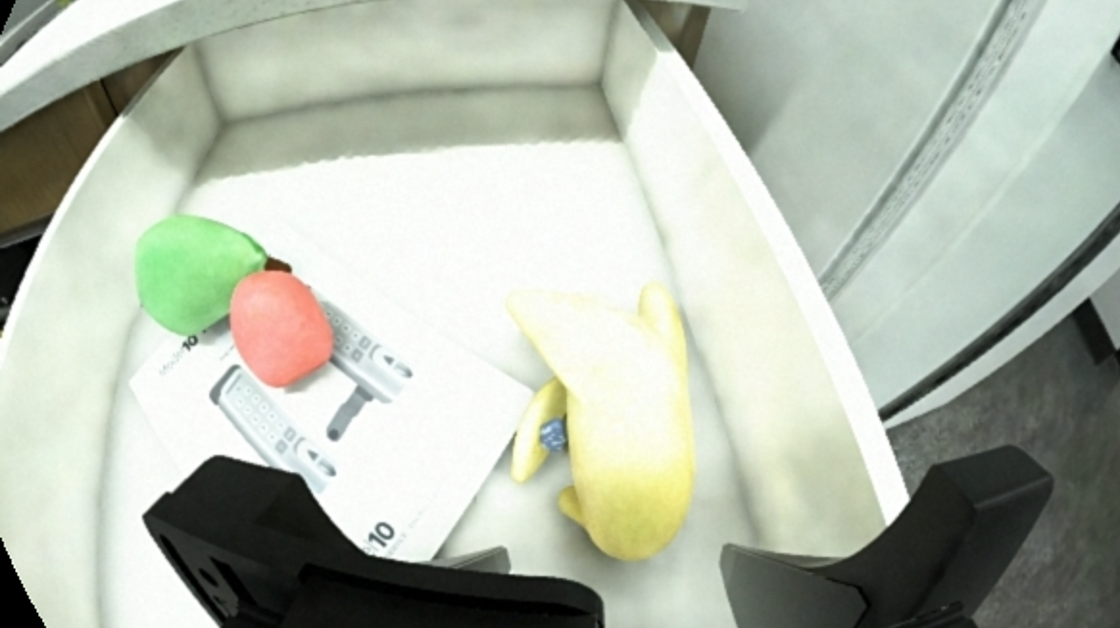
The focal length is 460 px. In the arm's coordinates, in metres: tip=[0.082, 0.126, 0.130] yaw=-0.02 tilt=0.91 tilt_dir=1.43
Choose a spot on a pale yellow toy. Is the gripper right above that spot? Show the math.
Pale yellow toy: at (640, 490)
Where the gripper would land: (598, 560)
Error right in the image ≈ 0.008 m
Error up in the image ≈ 0.024 m
Image right, in the arm's axes = (cos(yaw), sin(yaw)) = (cos(-0.02), sin(-0.02)) = (1.000, -0.020)
Image up, in the arm's axes = (-sin(yaw), cos(yaw)) = (0.020, 1.000)
Move = error right * image right + error up * image up = 0.008 * (1.000, -0.020) + 0.024 * (0.020, 1.000) = (0.008, 0.024) m
Goal = tip + move = (0.082, 0.126) + (0.008, 0.024) = (0.090, 0.150) m
Distance to move = sqrt(0.008^2 + 0.024^2) = 0.025 m
Lined up (within 0.02 m)? 0.025 >= 0.02, so no
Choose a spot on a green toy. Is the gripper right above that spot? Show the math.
Green toy: at (189, 298)
Where the gripper would land: (598, 560)
Error right in the image ≈ -0.219 m
Error up in the image ≈ 0.087 m
Image right, in the arm's axes = (cos(yaw), sin(yaw)) = (cos(-0.02), sin(-0.02)) = (1.000, -0.020)
Image up, in the arm's axes = (-sin(yaw), cos(yaw)) = (0.020, 1.000)
Move = error right * image right + error up * image up = -0.219 * (1.000, -0.020) + 0.087 * (0.020, 1.000) = (-0.217, 0.091) m
Goal = tip + move = (0.082, 0.126) + (-0.217, 0.091) = (-0.135, 0.217) m
Distance to move = sqrt((-0.217)^2 + 0.091^2) = 0.235 m
Lined up (within 0.02 m)? 0.235 >= 0.02, so no
